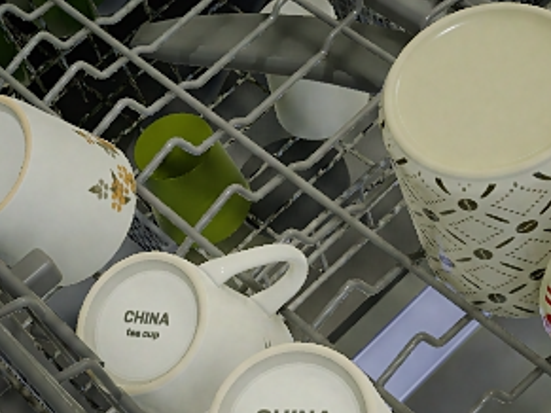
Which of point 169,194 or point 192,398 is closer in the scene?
point 192,398

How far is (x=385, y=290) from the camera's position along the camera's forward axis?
3.004 ft

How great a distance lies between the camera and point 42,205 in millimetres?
517

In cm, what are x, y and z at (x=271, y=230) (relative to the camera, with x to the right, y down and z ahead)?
(-0.3, 1.7, 96.3)

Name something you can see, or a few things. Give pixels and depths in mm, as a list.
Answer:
- cream diamond mug (508, 146): 440 mm

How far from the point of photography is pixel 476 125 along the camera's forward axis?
448mm

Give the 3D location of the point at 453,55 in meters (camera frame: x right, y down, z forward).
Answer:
(0.062, -0.053, 0.467)

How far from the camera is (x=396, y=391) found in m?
0.885

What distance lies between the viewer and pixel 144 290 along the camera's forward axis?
46.9cm

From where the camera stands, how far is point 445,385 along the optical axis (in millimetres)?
883

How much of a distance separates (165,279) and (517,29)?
151mm

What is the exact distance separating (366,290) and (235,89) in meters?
0.587

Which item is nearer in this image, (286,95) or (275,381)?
(275,381)

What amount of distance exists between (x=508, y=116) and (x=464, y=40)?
38mm

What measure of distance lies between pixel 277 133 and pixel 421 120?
596 mm

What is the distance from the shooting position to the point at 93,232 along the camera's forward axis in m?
0.542

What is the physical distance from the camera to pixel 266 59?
0.663 m

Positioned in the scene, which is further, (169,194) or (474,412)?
(169,194)
